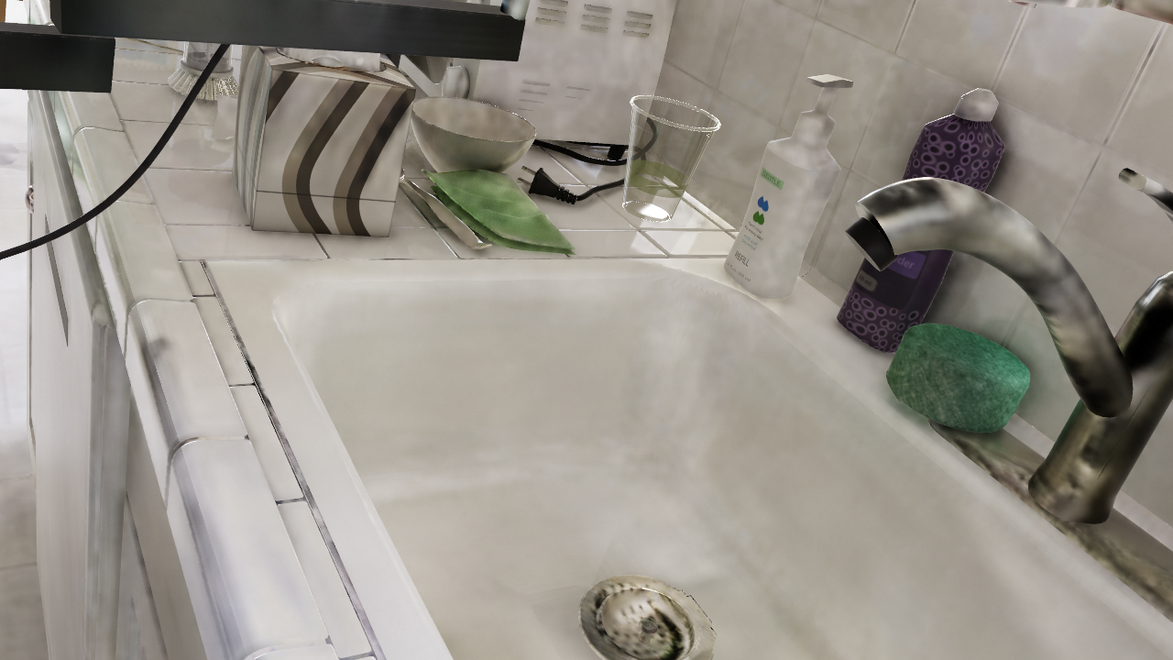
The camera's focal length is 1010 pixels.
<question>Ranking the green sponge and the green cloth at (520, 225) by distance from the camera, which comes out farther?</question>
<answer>green cloth</answer>
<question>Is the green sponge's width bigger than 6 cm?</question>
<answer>yes</answer>
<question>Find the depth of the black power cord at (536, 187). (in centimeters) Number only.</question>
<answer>101.7</answer>
